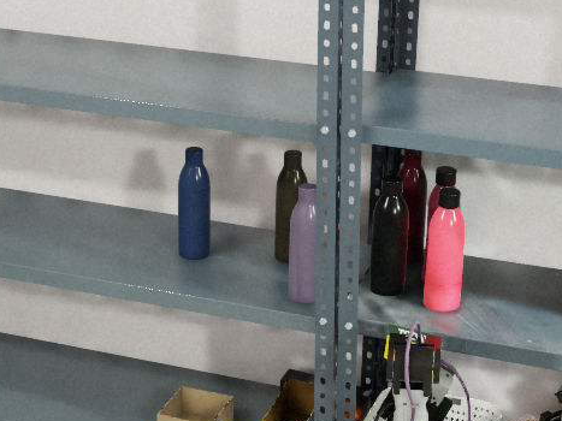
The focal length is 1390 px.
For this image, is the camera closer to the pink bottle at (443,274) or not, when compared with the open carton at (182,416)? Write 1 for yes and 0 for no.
1
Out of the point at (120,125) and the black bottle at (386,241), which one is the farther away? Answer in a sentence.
It's the point at (120,125).
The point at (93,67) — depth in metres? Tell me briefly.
2.80 metres, roughly.
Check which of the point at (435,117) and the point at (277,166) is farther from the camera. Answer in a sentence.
The more distant is the point at (277,166).
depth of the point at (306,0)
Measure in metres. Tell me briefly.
Close to 2.83 metres.
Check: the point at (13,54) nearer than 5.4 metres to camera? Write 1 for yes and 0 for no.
1
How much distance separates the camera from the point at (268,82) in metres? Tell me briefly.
Estimated at 2.73 metres.
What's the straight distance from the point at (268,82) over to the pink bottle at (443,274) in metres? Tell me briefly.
approx 0.51 metres
